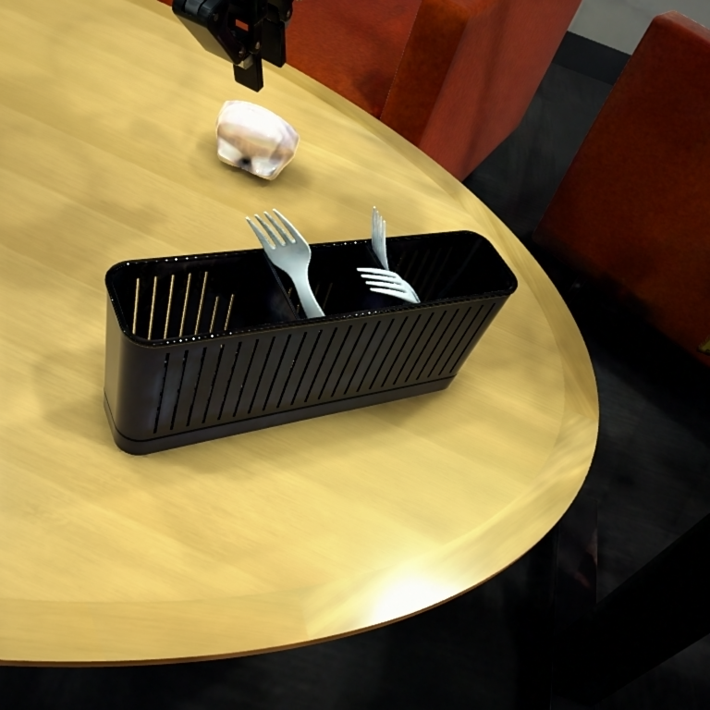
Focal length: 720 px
Operator: Order the point at x=442, y=455 and the point at x=348, y=223 by distance to the camera: which is closest?
Robot: point at x=442, y=455
Operator: Order the white fork near x=376, y=238 and the point at x=388, y=65 by distance to the camera: which is closest?
Robot: white fork near x=376, y=238
Operator: Order the point at x=176, y=320 and the point at x=658, y=203 by distance to the camera: which is closest?
Robot: point at x=176, y=320
Operator: In this picture, how far from the camera is the point at x=406, y=295 in millimeters? Digits only.
Robot: 437
